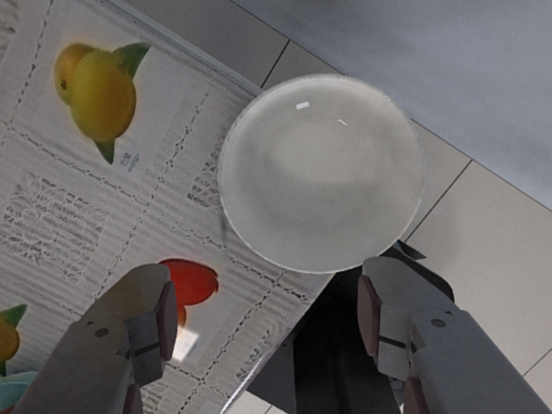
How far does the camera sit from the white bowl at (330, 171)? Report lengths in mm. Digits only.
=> 281
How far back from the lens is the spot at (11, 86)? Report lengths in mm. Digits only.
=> 271
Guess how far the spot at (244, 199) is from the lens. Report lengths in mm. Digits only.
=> 267
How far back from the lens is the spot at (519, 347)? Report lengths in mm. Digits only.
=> 1214
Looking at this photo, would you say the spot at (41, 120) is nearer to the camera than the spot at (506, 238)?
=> Yes.
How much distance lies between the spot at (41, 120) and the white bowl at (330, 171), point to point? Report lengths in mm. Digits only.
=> 230
